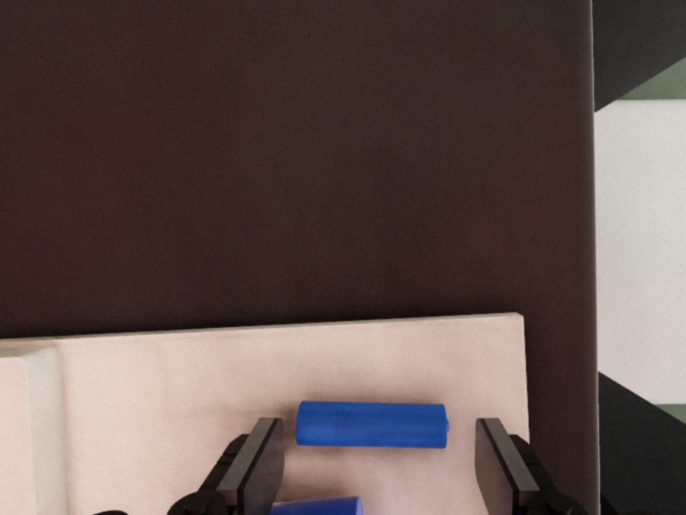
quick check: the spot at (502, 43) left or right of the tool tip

Right

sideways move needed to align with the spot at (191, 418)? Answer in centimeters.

6.8 centimeters to the left

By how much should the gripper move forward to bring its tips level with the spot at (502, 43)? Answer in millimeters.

35 millimeters

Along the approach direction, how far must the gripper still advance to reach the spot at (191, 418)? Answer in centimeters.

1.1 centimeters

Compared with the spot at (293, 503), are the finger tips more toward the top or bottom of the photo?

Top

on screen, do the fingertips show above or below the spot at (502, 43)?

Below

